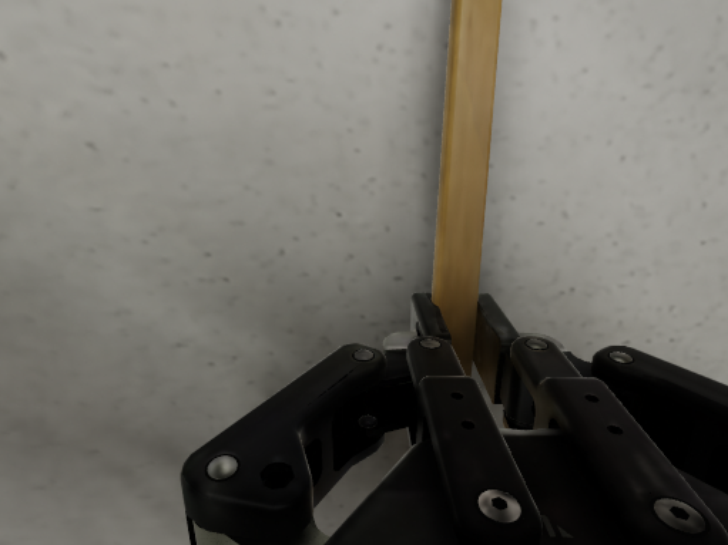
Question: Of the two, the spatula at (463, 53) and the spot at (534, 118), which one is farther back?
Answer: the spot at (534, 118)

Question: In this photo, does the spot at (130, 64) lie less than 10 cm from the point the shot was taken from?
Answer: no

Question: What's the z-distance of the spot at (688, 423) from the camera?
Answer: 11.5 cm

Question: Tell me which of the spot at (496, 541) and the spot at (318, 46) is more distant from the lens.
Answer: the spot at (318, 46)

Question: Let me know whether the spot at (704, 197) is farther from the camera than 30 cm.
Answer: no

